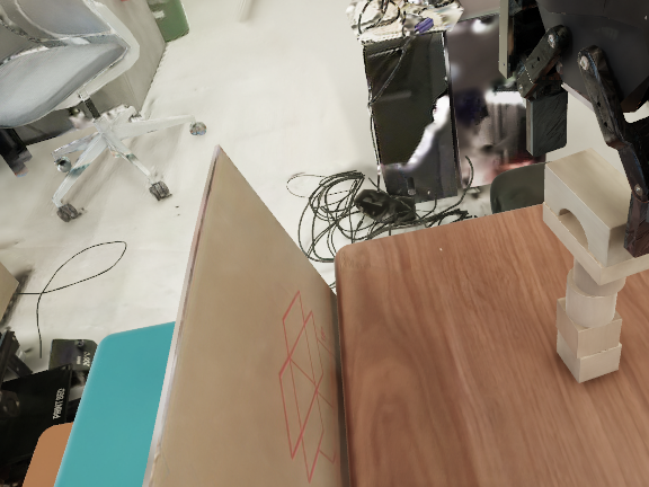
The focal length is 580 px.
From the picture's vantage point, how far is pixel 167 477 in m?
0.26

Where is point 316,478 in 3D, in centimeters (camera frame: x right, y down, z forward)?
(-0.6, 15.9, 39.1)

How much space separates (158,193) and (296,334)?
5.622ft

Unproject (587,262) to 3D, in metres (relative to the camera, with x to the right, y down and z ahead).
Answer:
(0.142, 0.010, 0.315)

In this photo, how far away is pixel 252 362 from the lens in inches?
14.71

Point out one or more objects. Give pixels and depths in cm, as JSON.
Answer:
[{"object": "light grey chair", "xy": [28, 107], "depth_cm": 190.6}, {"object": "wooden cylinder block", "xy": [601, 309], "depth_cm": 35.0}]

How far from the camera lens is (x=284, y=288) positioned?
18.23 inches

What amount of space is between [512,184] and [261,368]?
120.2 centimetres

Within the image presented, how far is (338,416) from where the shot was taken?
1.528 feet

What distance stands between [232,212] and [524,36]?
22.7 centimetres

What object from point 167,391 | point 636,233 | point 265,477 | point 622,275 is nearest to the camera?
point 636,233

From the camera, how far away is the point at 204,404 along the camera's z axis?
310mm

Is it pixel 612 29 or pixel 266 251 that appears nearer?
pixel 612 29

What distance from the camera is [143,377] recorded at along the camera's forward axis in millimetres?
507

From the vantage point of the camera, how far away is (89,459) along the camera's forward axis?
0.46 m

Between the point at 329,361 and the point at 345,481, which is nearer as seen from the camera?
the point at 345,481

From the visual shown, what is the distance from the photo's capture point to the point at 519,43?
32.1 centimetres

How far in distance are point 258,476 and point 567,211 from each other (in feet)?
0.76
